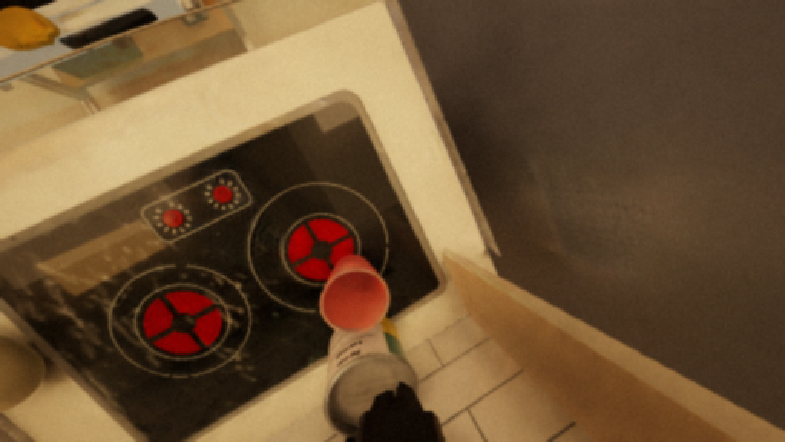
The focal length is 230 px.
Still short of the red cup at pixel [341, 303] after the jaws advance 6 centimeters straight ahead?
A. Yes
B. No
B.
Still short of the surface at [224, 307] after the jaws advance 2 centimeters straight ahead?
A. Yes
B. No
A.
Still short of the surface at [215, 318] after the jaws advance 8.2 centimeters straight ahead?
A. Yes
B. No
B.
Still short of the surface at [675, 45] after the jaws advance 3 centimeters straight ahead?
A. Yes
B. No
B.
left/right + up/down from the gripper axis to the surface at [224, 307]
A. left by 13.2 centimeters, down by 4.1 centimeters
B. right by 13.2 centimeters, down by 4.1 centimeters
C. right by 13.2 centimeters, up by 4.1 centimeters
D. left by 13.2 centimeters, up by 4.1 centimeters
D.
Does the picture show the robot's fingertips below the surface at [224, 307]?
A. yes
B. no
A.
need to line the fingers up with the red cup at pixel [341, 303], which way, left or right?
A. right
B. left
B.
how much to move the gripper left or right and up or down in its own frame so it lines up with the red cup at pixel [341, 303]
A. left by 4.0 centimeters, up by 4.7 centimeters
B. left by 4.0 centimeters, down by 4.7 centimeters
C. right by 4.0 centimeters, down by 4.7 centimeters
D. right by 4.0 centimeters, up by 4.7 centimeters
A.
